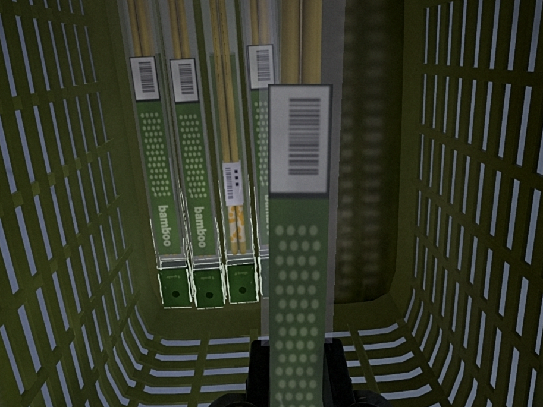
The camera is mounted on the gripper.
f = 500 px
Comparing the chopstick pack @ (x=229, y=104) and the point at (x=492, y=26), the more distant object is the chopstick pack @ (x=229, y=104).
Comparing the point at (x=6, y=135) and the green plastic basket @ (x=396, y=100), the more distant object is the green plastic basket @ (x=396, y=100).
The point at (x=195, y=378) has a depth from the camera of 0.395 m.
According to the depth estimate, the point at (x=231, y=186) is 0.403 m from the camera.
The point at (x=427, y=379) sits 0.371 m from the camera.
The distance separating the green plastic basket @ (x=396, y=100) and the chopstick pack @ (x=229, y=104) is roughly 0.135 m.
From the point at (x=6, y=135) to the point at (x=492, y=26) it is 0.262 m.
